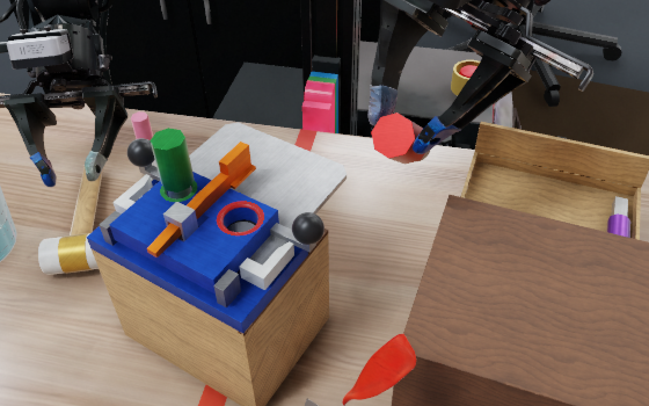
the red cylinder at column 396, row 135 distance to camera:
41.6 cm
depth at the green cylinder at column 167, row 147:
42.7 cm
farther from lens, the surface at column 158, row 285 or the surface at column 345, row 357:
the surface at column 345, row 357
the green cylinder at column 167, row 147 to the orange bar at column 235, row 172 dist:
5.8 cm
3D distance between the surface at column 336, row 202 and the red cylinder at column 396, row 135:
25.2 cm
